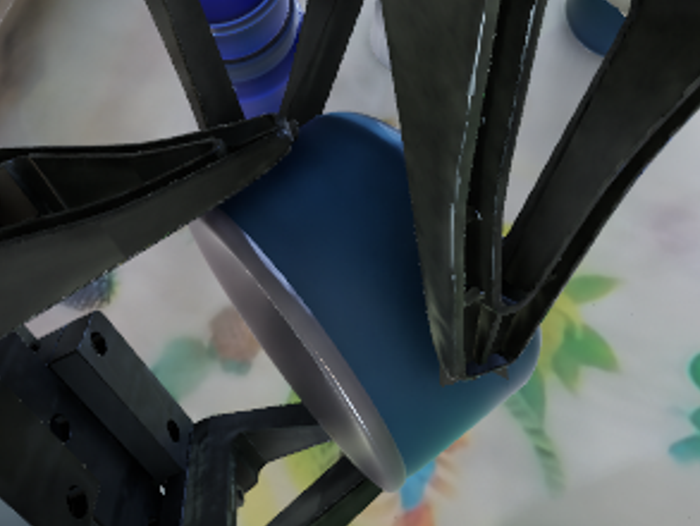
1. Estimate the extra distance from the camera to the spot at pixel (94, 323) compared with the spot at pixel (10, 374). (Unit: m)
0.027m.
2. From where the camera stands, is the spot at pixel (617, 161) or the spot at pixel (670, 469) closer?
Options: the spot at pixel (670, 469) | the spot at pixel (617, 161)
the spot at pixel (617, 161)
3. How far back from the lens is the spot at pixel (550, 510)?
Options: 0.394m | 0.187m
0.394m
